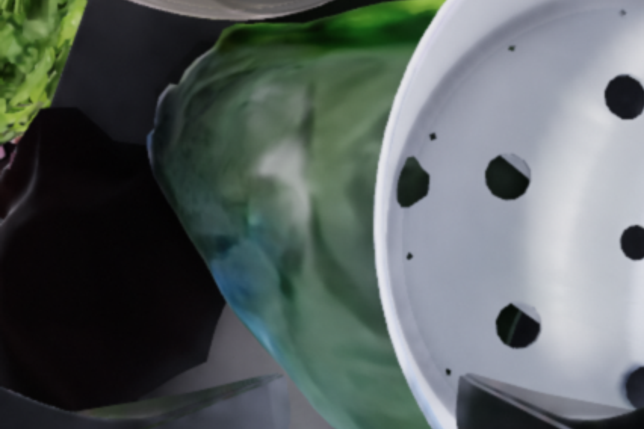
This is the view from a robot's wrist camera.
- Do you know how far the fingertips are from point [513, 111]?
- 133 millimeters away.
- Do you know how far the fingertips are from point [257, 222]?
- 113 millimeters away.
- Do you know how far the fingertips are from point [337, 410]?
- 121 millimeters away.
